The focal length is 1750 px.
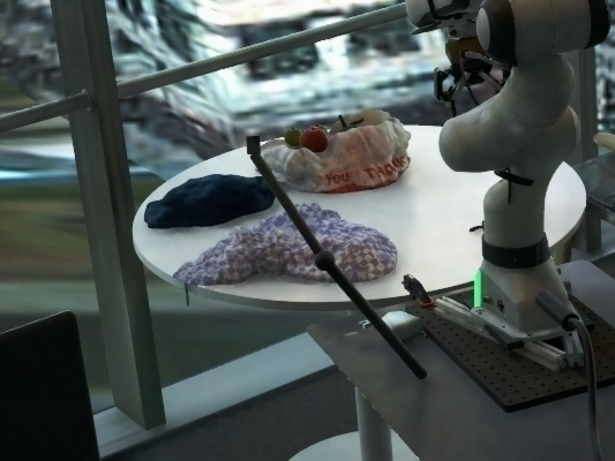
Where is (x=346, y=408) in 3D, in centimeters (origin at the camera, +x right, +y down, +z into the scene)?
(10.3, 46.6, 456.6)

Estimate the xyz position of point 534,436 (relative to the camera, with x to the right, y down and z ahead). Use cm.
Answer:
(37.4, 33.9, 287.4)

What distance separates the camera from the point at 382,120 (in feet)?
13.599

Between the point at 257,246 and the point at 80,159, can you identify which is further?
the point at 80,159

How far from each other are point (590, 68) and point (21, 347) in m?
2.854

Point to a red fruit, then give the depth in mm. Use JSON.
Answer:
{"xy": [310, 135], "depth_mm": 3983}

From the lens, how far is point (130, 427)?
4.551m

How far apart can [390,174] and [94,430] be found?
1.458 meters

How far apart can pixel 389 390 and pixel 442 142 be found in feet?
1.466

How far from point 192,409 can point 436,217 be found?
3.690 feet

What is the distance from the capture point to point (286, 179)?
4.013m

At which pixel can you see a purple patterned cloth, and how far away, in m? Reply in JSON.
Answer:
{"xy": [272, 255], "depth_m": 3.564}

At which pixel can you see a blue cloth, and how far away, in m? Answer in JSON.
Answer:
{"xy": [225, 202], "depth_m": 3.858}

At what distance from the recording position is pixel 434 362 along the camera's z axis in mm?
3152

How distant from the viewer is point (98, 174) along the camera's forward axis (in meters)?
4.292

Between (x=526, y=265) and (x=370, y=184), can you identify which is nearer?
(x=526, y=265)

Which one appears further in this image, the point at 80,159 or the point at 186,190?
the point at 80,159

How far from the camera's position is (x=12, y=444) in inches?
102.92

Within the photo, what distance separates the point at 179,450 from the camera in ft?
14.604

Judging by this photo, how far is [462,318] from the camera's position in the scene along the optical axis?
10.662 ft
